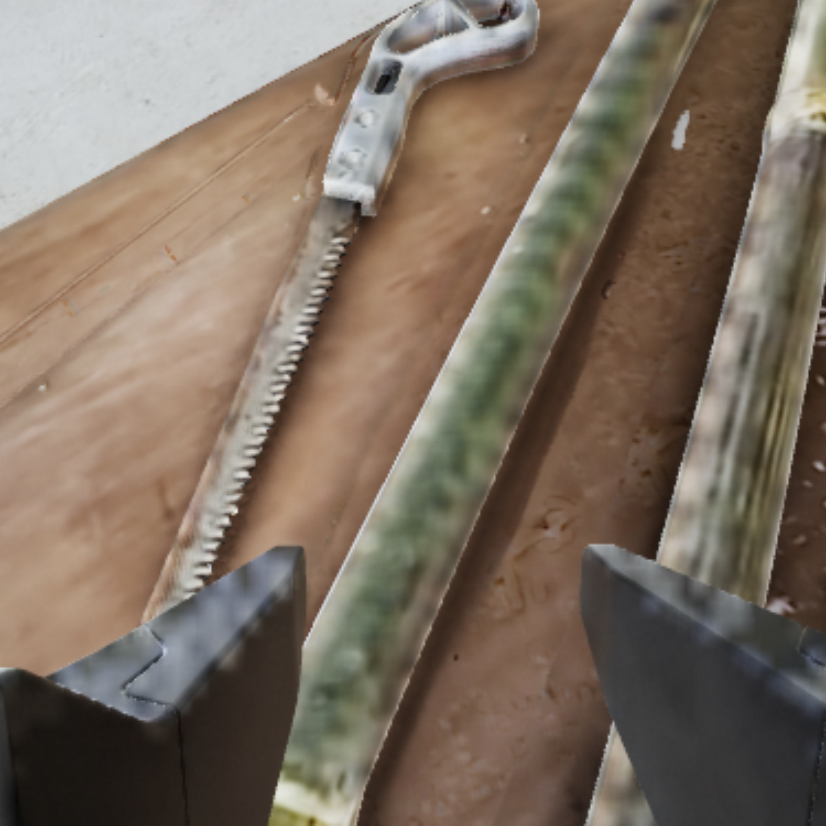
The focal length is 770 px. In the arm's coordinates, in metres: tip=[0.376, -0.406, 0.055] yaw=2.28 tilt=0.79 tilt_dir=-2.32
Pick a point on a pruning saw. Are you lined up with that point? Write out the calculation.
Pruning saw: pixel (362, 175)
Spot straight below the gripper: (461, 718)
Gap right in the image ~ -0.028 m
Gap up in the image ~ 0.198 m
Image right, in the arm's axes = (cos(yaw), sin(yaw)) = (cos(2.28), sin(2.28)) = (-0.651, 0.759)
Image up, in the arm's axes = (-sin(yaw), cos(yaw)) = (-0.759, -0.651)
Move = gap right * image right + gap up * image up = -0.028 * (-0.651, 0.759) + 0.198 * (-0.759, -0.651) = (-0.132, -0.150) m
Target = tip + move = (0.376, -0.406) + (-0.132, -0.150) = (0.244, -0.556) m
Distance to move = sqrt((-0.132)**2 + (-0.150)**2) = 0.200 m
Lined up (within 0.02 m)? 0.200 >= 0.02, so no
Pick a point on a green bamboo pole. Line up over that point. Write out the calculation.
Green bamboo pole: pixel (712, 531)
Spot straight below the gripper: (461, 718)
Gap right in the image ~ 0.069 m
Gap up in the image ~ 0.042 m
Image right, in the arm's axes = (cos(yaw), sin(yaw)) = (cos(2.28), sin(2.28)) = (-0.651, 0.759)
Image up, in the arm's axes = (-sin(yaw), cos(yaw)) = (-0.759, -0.651)
Move = gap right * image right + gap up * image up = 0.069 * (-0.651, 0.759) + 0.042 * (-0.759, -0.651) = (-0.077, 0.025) m
Target = tip + move = (0.376, -0.406) + (-0.077, 0.025) = (0.299, -0.381) m
Distance to move = sqrt((-0.077)**2 + 0.025**2) = 0.081 m
Lined up before moving (within 0.02 m)? 0.081 >= 0.02, so no
